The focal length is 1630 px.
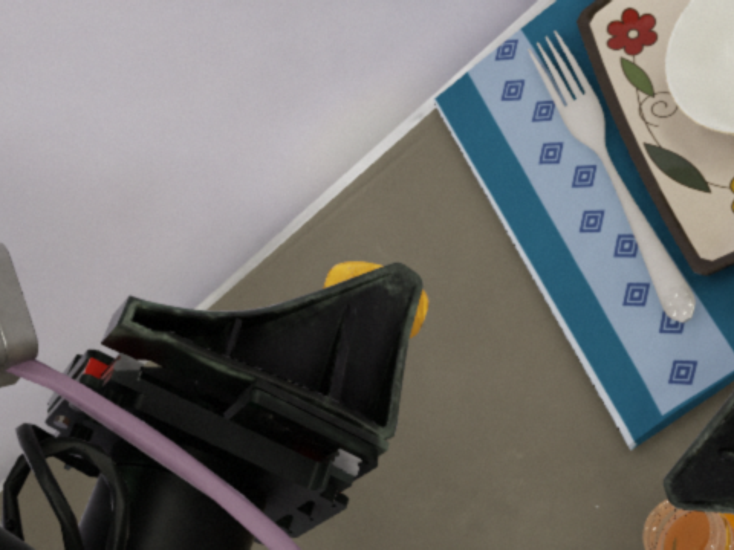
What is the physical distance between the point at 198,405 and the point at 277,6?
1.766ft

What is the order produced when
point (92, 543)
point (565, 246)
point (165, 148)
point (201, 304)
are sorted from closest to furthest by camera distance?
point (92, 543)
point (565, 246)
point (165, 148)
point (201, 304)

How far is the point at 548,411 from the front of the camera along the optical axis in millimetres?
940

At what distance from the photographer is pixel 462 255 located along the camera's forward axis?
1.019 metres

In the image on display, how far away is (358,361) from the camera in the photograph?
0.581 m

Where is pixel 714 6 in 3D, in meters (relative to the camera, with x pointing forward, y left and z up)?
(0.921, -0.196, 0.151)

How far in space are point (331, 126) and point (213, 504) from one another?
613 mm

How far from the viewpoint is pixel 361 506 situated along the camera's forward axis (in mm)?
986

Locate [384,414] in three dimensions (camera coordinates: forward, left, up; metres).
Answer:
(0.564, -0.006, -0.048)

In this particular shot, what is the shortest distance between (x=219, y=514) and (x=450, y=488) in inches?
17.02

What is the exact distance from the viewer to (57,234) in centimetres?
108.8

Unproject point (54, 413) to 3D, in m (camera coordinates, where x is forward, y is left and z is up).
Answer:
(0.568, 0.109, -0.048)

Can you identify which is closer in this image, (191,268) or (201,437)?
(201,437)

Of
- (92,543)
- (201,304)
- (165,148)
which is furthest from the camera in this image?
(201,304)

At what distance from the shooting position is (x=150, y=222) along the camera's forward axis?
111.6cm

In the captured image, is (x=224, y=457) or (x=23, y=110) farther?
(x=23, y=110)

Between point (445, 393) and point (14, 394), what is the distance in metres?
0.358

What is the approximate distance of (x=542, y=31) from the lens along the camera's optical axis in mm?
1048

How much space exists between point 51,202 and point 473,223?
0.276 meters

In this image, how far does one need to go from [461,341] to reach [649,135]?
0.550ft

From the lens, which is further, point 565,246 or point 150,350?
point 565,246

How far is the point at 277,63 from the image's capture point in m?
1.065

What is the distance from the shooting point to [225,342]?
54.5 centimetres
